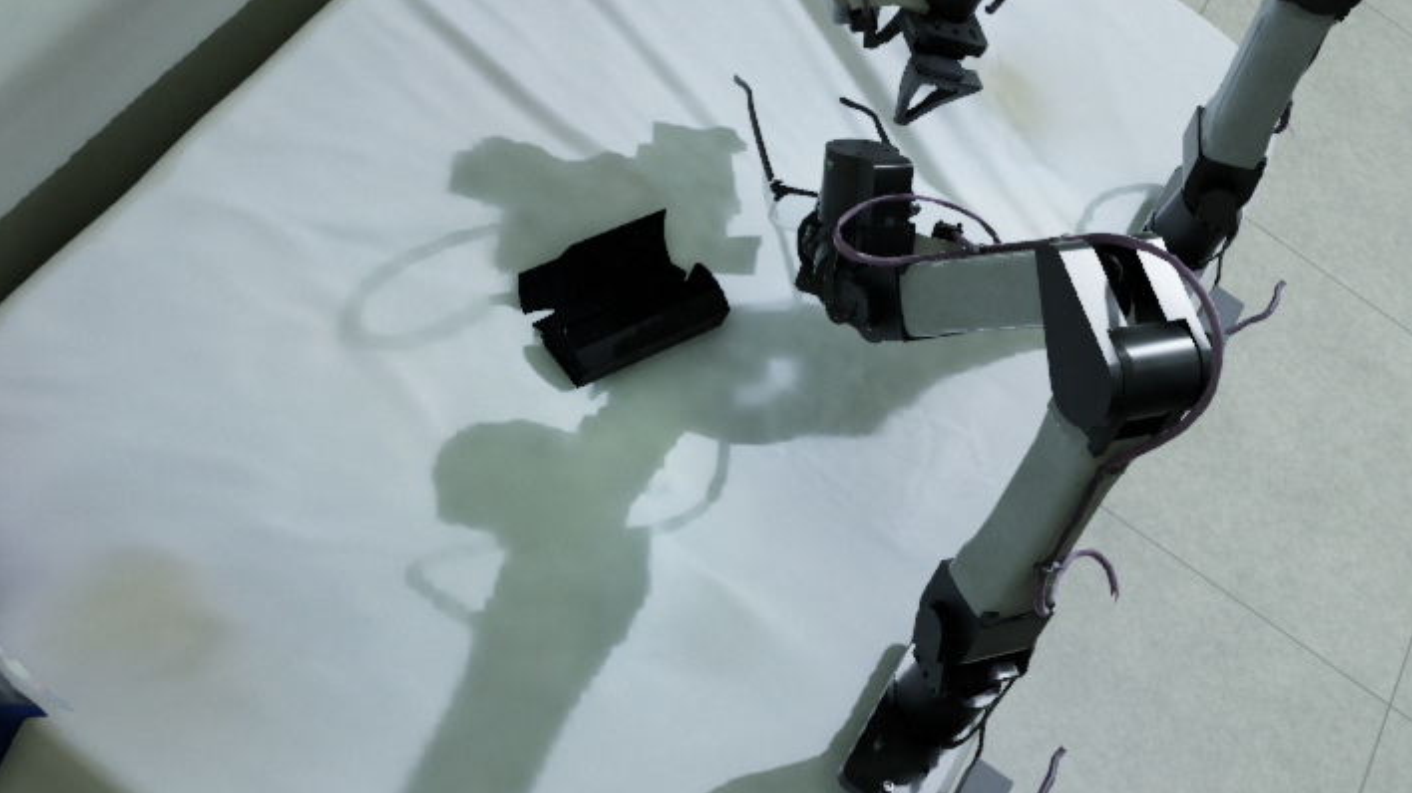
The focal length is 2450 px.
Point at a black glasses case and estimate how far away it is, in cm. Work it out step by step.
Location: (591, 295)
Endpoints: (594, 236), (648, 357)
Span in the image = sqrt((648 - 594)**2 + (357 - 236)**2) = 133 px
Actual span ~ 10.9 cm
Distance from the camera = focal length * actual span / span in the image = 2450 * 10.9 / 133 = 200.8 cm
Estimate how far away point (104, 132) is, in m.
2.197
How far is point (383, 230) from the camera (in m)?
1.947
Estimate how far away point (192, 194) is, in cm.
188.4
